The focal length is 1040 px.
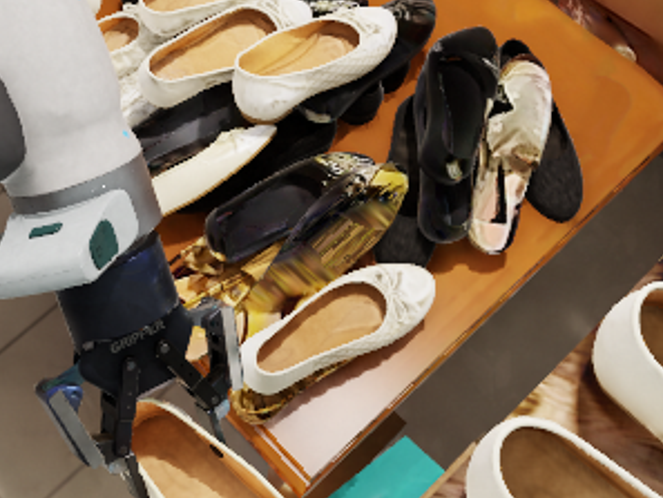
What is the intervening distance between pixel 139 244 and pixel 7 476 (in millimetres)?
1332

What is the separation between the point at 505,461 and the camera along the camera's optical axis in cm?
54.3

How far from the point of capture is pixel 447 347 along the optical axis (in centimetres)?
119.8

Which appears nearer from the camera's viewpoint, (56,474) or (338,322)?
(338,322)

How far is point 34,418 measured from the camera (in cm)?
187.5

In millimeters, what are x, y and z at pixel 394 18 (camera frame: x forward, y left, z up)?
(1244, -75, 277)

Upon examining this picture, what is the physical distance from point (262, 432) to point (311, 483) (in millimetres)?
75

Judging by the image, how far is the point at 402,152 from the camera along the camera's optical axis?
4.200 feet

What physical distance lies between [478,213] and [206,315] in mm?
586

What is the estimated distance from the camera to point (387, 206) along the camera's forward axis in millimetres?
1219

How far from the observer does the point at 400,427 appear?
1310 mm

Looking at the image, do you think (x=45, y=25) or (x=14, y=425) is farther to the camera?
(x=14, y=425)

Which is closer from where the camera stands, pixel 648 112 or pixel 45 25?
pixel 45 25

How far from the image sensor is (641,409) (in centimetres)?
54.6

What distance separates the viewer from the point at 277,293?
1.152 m

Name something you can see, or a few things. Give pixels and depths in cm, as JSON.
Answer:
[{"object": "cream flat", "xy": [177, 195], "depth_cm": 114.7}]

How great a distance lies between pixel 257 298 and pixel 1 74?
600mm

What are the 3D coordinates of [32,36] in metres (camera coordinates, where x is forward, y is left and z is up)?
(0.571, 0.170, 0.120)
